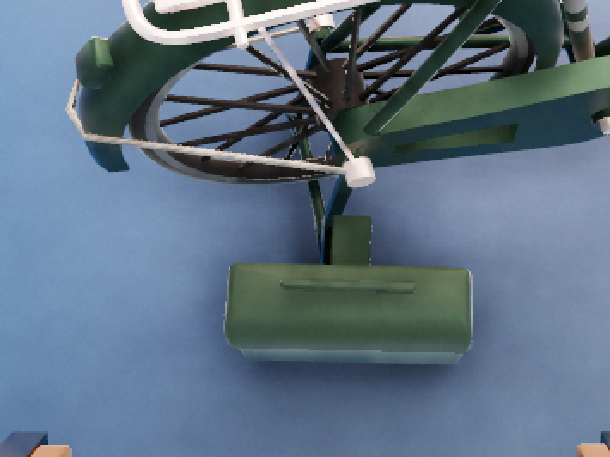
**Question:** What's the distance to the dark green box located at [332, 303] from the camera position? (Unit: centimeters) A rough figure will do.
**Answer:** The depth is 13 centimeters.

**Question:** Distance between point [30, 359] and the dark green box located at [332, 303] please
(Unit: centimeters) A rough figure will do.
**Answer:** They're about 7 centimeters apart.

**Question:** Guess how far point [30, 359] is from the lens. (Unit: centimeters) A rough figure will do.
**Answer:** Approximately 16 centimeters.

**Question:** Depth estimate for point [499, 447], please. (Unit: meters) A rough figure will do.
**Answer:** It's roughly 0.15 meters from the lens.

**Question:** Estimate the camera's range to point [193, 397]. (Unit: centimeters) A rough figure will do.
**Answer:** About 16 centimeters from the camera.

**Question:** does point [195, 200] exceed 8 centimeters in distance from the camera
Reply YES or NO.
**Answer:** YES

